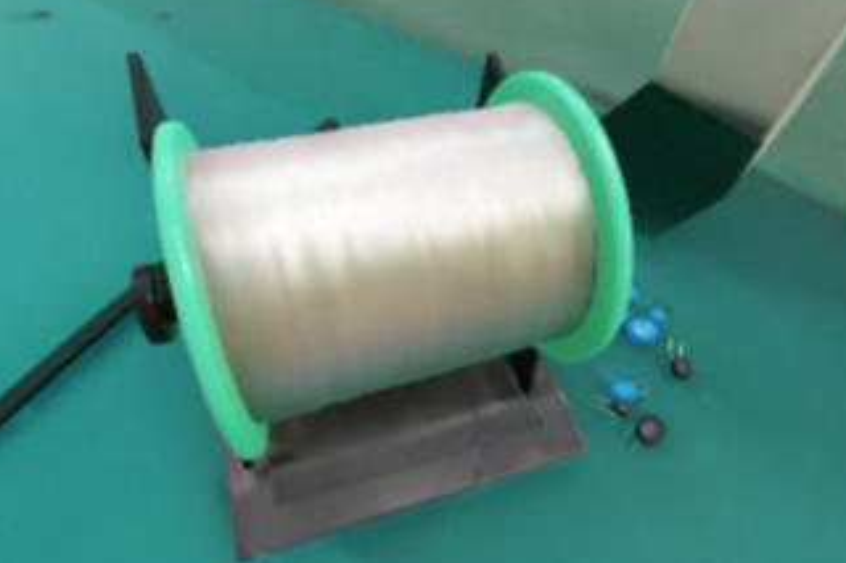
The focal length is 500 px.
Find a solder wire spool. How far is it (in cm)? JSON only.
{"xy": [257, 289], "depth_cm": 6.9}
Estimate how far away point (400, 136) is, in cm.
8.2
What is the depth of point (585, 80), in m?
0.264
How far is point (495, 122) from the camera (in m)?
0.086
